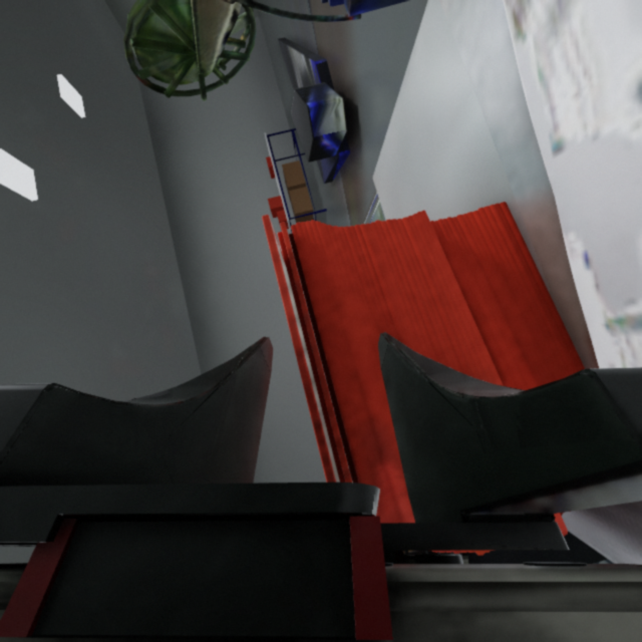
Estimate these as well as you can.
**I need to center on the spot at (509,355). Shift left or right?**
right

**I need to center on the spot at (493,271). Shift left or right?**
right

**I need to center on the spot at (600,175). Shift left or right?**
right

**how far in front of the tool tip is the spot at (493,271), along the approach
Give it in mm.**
88 millimeters

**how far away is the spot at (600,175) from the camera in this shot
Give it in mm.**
153 millimeters

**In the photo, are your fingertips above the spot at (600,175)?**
no

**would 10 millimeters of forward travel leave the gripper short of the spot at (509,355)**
yes

